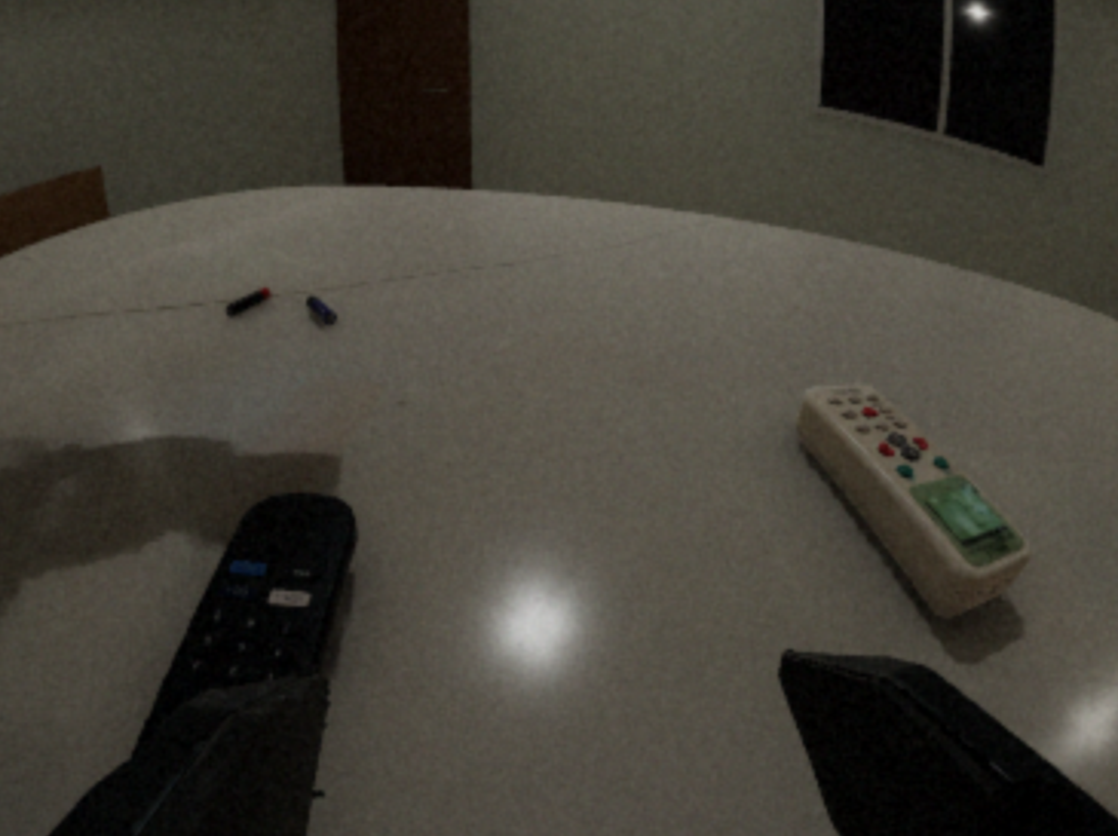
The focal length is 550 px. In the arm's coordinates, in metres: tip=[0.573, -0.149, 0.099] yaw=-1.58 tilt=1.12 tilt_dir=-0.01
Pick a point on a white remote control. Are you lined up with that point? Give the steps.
White remote control: at (883, 463)
Spot straight below the gripper: (536, 800)
Error right in the image ≈ 0.146 m
Error up in the image ≈ 0.095 m
Image right, in the arm's axes = (cos(yaw), sin(yaw)) = (cos(-1.58), sin(-1.58)) = (-0.009, -1.000)
Image up, in the arm's axes = (-sin(yaw), cos(yaw)) = (1.000, -0.009)
Move = error right * image right + error up * image up = 0.146 * (-0.009, -1.000) + 0.095 * (1.000, -0.009) = (0.094, -0.147) m
Target = tip + move = (0.573, -0.149) + (0.094, -0.147) = (0.667, -0.296) m
Length of the move = sqrt(0.094^2 + (-0.147)^2) = 0.174 m
Lined up (within 0.02 m)? 0.174 >= 0.02, so no
